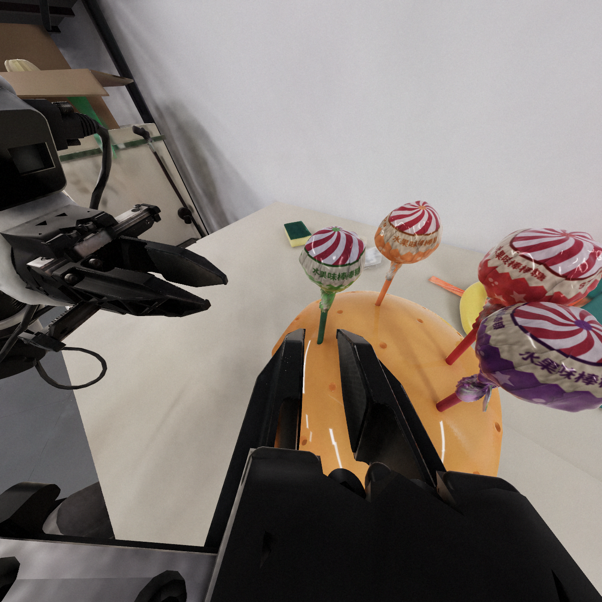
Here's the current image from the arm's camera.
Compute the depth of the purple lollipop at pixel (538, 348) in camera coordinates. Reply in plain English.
I'd estimate 0.045 m.
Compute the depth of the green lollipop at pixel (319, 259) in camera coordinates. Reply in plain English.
I'd estimate 0.072 m.
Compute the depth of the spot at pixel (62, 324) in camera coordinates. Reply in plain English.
I'd estimate 0.111 m.
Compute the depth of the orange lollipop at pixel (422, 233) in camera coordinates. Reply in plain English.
I'd estimate 0.079 m.
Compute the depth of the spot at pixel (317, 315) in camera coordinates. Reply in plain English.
I'd estimate 0.150 m.
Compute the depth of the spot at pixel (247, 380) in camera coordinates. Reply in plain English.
I'd estimate 0.340 m.
